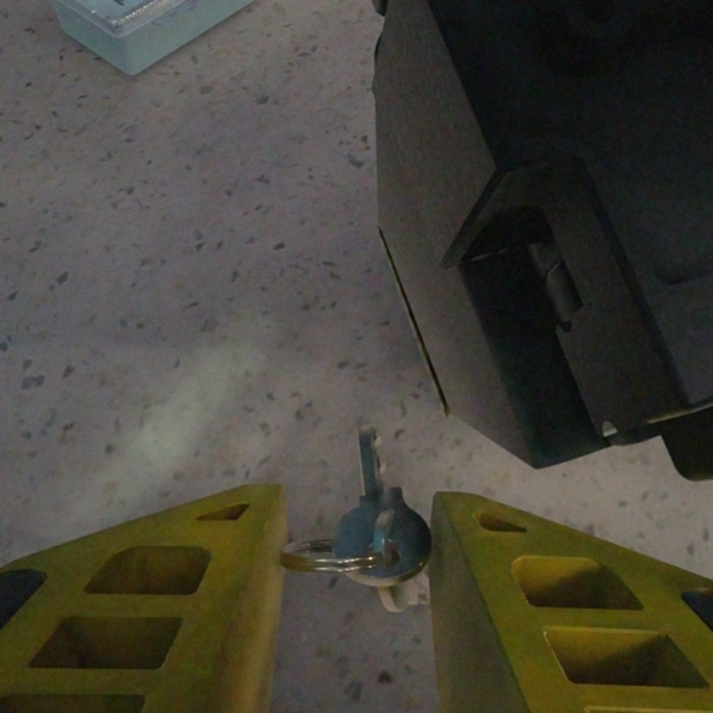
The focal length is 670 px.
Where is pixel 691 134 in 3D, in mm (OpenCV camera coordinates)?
(24, -16, 48)

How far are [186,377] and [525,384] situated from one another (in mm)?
90

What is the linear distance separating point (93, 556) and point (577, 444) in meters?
0.054

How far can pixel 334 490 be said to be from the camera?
135 mm

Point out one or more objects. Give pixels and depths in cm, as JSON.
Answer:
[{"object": "keys", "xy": [387, 527], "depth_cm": 8.9}]

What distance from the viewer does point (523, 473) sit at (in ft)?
0.451

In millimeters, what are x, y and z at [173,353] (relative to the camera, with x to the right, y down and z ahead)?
(-42, -1, 151)

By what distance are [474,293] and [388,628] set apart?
71 mm

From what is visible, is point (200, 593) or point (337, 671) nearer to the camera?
point (200, 593)

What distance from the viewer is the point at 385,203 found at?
108mm

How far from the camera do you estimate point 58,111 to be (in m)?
0.190

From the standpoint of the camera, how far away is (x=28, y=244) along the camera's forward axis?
166 millimetres

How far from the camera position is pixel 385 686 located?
0.386 feet

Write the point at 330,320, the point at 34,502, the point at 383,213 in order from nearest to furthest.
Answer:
the point at 383,213, the point at 34,502, the point at 330,320

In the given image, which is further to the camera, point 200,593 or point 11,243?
point 11,243

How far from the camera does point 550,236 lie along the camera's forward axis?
0.059m

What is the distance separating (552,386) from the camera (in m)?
0.077

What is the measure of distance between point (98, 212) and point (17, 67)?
0.220ft
